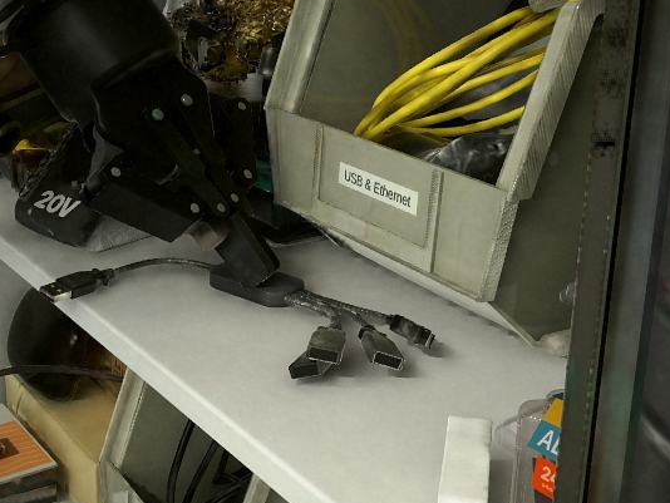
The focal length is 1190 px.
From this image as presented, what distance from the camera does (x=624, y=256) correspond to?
0.847ft

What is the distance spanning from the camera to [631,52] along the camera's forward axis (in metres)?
0.233

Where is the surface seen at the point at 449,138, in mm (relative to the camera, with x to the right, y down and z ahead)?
(67, -66, 700)

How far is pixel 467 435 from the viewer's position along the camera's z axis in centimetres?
44.5

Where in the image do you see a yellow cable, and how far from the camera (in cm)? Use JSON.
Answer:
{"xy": [403, 97], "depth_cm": 60.2}

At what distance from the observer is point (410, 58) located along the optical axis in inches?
27.76

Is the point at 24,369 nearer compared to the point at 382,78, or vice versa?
the point at 382,78

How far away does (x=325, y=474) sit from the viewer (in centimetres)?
46.8

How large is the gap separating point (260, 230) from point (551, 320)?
0.730 feet

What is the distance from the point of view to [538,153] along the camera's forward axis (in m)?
0.522

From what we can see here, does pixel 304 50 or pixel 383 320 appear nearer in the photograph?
pixel 383 320

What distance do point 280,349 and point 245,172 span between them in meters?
0.110

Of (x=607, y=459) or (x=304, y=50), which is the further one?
(x=304, y=50)

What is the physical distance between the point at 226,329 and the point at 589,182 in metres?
0.369

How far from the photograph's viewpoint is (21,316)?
110.5 cm

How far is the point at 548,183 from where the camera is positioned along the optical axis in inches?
21.94

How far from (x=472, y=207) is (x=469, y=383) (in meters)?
0.081

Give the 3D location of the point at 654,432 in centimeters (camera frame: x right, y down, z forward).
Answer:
(6.7, 3.8, 25.4)
